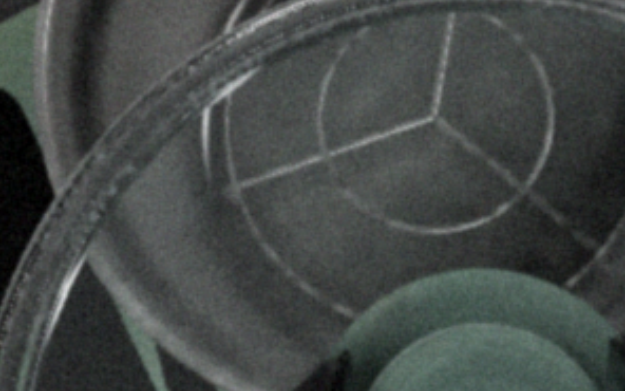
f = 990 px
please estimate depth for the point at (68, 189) 6.5 inches
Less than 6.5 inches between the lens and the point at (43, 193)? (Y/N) N
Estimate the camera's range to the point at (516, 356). 4.3 inches
